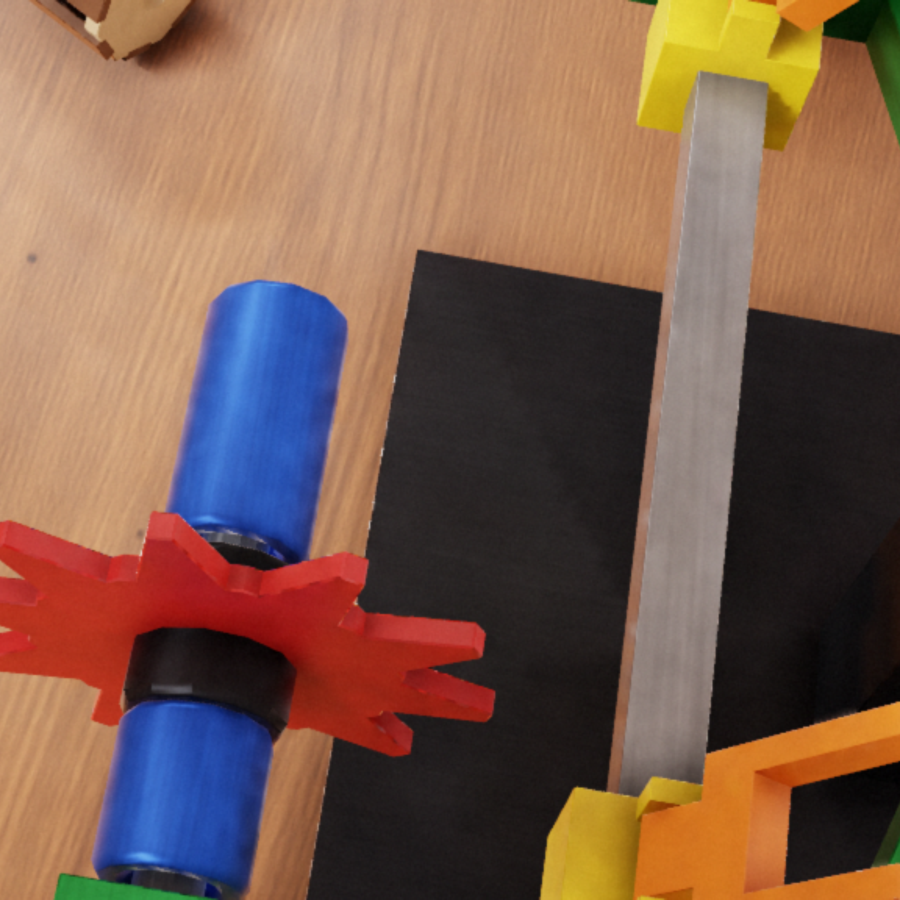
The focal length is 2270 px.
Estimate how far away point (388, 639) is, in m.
0.315
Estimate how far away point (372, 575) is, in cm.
44.8
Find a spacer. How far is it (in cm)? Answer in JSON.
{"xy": [269, 455], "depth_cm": 33.5}
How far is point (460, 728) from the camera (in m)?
0.436
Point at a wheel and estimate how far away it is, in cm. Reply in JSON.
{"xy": [250, 610], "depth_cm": 31.2}
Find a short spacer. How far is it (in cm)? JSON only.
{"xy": [160, 819], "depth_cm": 31.0}
